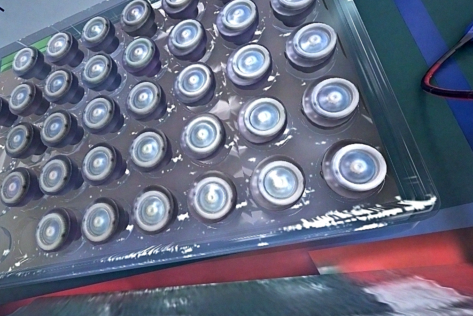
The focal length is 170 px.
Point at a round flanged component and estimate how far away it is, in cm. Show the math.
Position in the image: (65, 48)
Opposite edges: (47, 59), (78, 44)
Apparent size = √((78 − 47)² + (59 − 44)²) = 34 px
Real size ≈ 3.7 cm
Distance = focal length × real size / apparent size = 170 × 3.7 / 34 = 18.5 cm
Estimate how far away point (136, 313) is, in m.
0.12
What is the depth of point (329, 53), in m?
0.13
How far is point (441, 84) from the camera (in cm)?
13.5
